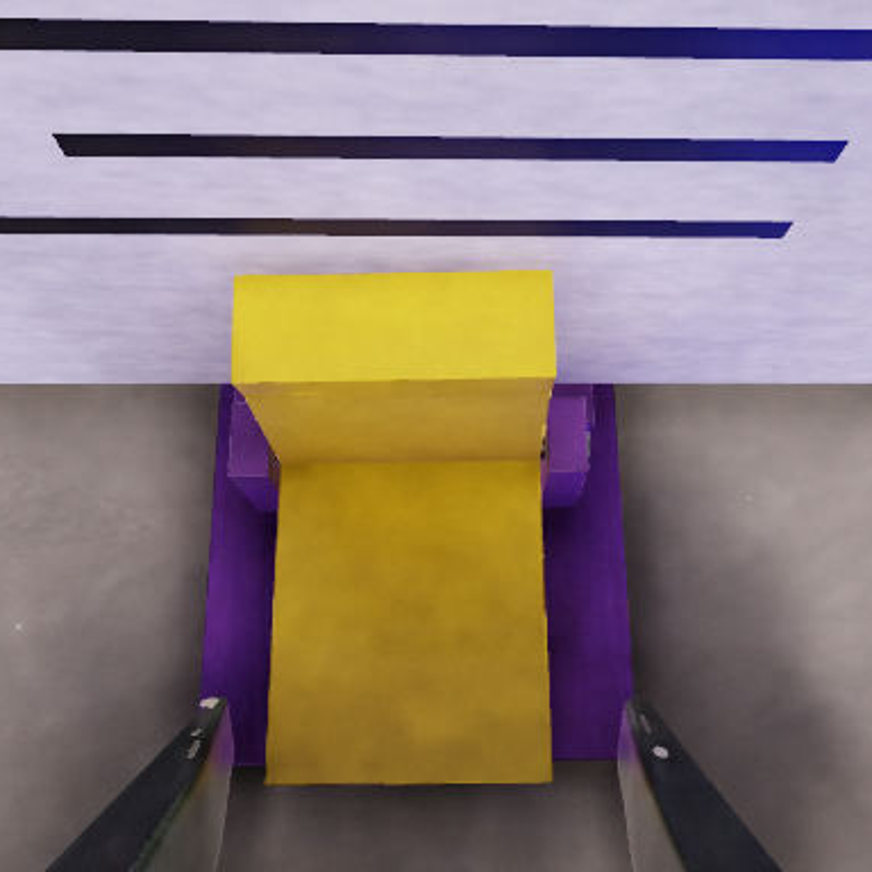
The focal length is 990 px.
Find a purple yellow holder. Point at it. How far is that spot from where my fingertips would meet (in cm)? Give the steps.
Where the fingertips would meet: at (423, 727), depth ~ 14.2 cm
Purple yellow holder: at (366, 530), depth ~ 14.8 cm
Ahead = object depth - fingertip depth = 14.8 - 14.2 = 0.6 cm
Right of the fingertips ~ -0.9 cm
Down from the fingertips ~ -2.8 cm
Straight-line distance = sqrt(ahead**2 + right**2 + down**2) = sqrt(0.6**2 + (-0.9)**2 + (-2.8)**2) = 3.0 cm
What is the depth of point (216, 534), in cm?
16.7
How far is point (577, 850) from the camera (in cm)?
15.9
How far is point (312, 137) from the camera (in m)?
0.099
